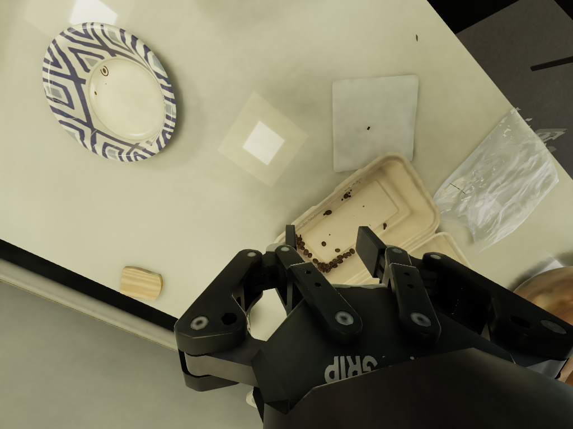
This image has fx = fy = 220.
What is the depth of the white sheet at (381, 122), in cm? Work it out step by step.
True size ~ 12.4 cm
Endpoints: (332, 124), (414, 122)
Size in the image = sqrt((414 - 332)**2 + (124 - 122)**2) = 82 px
Depth = focal length * true size / size in the image = 220 * 12.4 / 82 = 33.3 cm
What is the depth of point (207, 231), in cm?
37.7
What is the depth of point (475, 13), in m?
0.446
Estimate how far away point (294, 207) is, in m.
0.369
